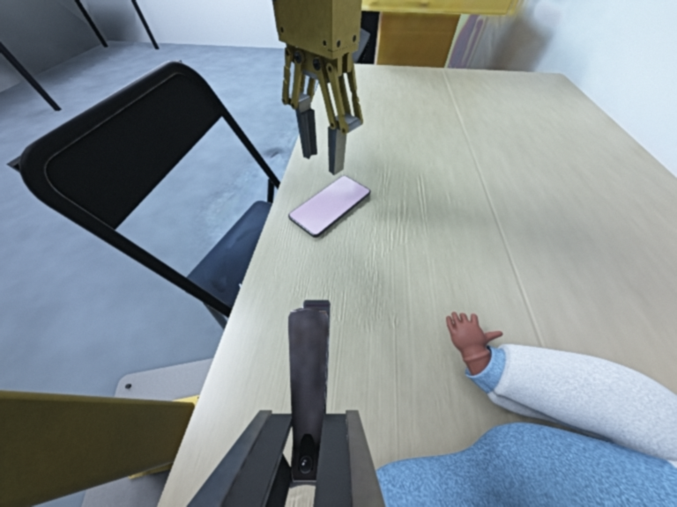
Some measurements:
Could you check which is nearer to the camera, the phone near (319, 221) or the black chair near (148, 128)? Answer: The closer one is the phone.
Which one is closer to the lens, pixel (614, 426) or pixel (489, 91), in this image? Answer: That's pixel (614, 426).
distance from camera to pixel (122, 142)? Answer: Looks like 454 mm.
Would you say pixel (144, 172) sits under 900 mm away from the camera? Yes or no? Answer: yes
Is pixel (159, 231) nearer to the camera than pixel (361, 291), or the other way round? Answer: The closer one is pixel (361, 291).
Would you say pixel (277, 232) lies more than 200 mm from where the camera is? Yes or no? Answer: yes
